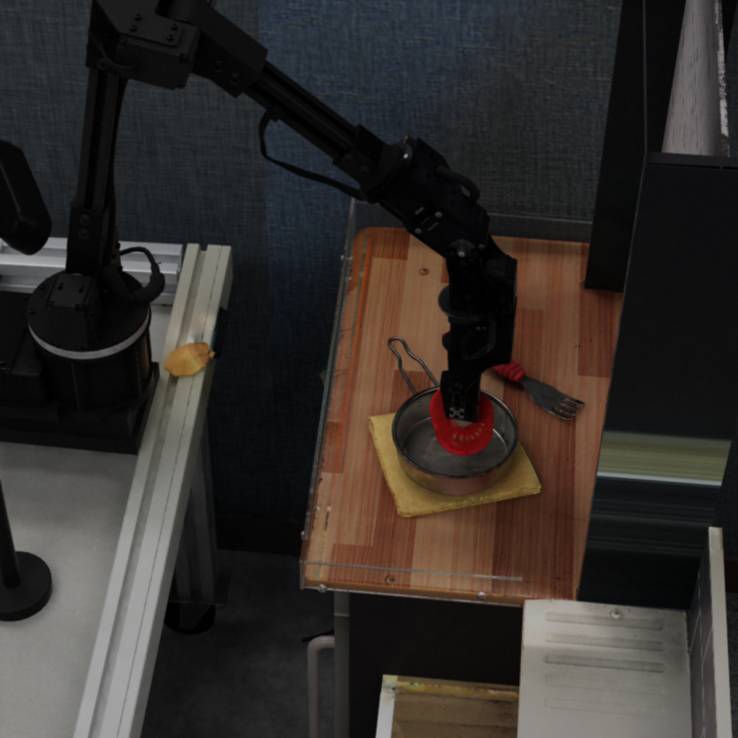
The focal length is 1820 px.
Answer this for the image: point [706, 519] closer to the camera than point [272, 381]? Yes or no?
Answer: yes
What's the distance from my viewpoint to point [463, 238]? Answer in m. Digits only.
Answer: 1.3
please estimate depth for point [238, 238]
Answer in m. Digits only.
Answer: 1.8
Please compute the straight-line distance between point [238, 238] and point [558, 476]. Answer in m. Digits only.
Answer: 0.5
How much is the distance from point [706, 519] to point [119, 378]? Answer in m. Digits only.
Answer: 0.5
